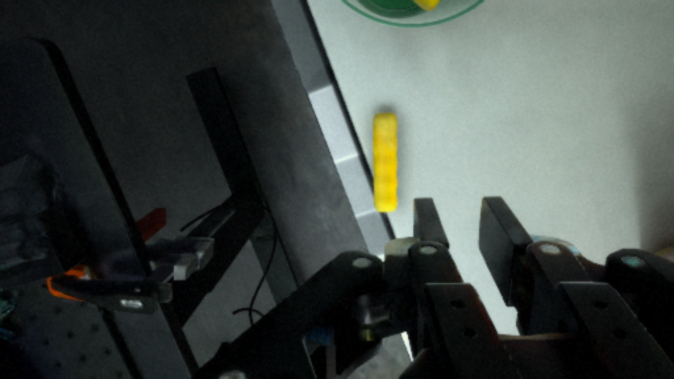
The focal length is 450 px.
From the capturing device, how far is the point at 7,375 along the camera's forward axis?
1.322 feet

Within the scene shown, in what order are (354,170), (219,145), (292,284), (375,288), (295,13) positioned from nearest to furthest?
(375,288) → (295,13) → (354,170) → (219,145) → (292,284)

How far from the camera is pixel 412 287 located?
119 millimetres

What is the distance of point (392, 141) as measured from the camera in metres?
0.243

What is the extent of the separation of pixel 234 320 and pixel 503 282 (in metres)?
1.235

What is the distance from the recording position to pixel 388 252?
0.135m

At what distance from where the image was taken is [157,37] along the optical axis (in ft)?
3.601

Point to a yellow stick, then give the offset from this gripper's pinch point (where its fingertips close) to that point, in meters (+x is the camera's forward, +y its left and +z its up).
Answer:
[388,159], offset (0.077, 0.016, 0.028)

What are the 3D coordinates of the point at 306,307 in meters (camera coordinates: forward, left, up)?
(0.103, 0.007, -0.027)

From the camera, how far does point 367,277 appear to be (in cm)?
11.4

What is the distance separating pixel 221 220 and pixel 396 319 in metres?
0.472

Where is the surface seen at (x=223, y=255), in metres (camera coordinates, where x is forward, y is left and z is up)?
(0.782, 0.196, -0.115)

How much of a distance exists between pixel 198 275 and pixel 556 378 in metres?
0.655

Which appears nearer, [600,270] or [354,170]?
[600,270]

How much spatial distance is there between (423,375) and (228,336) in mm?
1307

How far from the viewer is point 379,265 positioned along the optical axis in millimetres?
118

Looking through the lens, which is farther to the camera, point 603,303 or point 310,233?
point 310,233

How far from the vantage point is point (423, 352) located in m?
0.095
